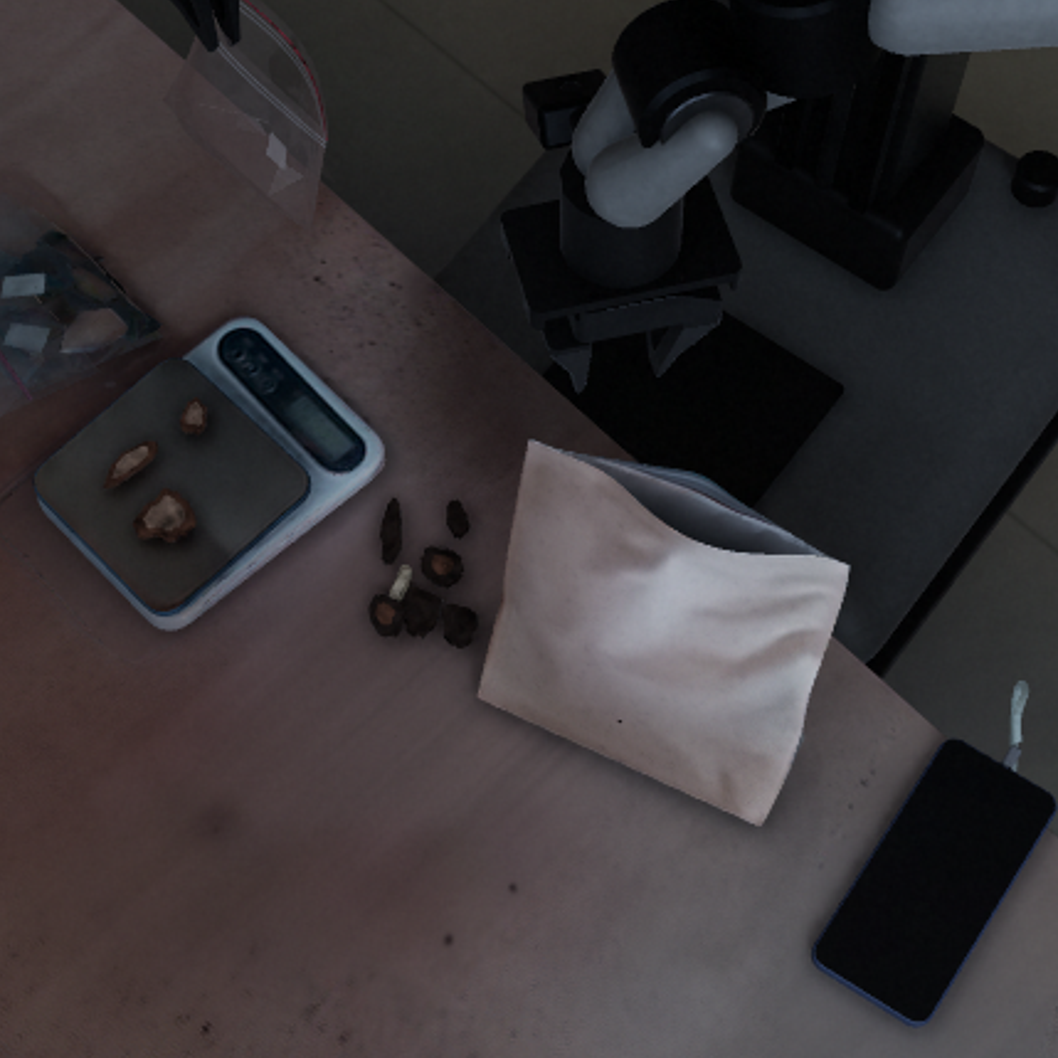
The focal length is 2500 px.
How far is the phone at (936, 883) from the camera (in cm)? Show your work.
Actual span ≈ 7.3 cm
Edge pixels: (875, 846), (991, 917)
Span in pixels = √((991 - 875)² + (917 - 846)²) = 136 px
Depth = focal length × actual span / span in pixels = 2500 × 7.3 / 136 = 134.2 cm
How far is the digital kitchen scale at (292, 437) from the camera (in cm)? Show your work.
Actual span ≈ 18.2 cm
Edge pixels: (96, 566), (317, 376)
Span in pixels = √((317 - 96)² + (566 - 376)²) = 291 px
Depth = focal length × actual span / span in pixels = 2500 × 18.2 / 291 = 156.4 cm
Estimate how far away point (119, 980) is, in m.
1.375
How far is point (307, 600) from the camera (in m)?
1.470
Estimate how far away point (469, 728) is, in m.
1.435
